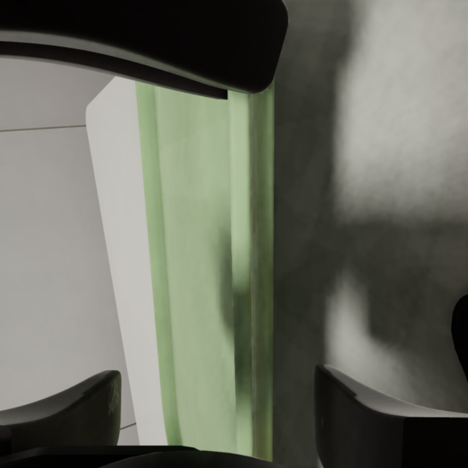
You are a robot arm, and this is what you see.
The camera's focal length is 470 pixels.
(1) I need to know whether pixel (120, 225) is less than 50 cm from the hand's fingertips.
A: No B: Yes
Solution: B
(2) How far do the fingertips need to slide left or right to match up with pixel (201, 130)?
Solution: Left by 0.9 cm
(3) How big is the gap between the gripper tips and pixel (212, 355)?
A: 9.1 cm B: 4.2 cm
Solution: A
(4) How far to go forward till I'm level with pixel (201, 130)?
A: 14.0 cm B: 6.8 cm
Solution: B
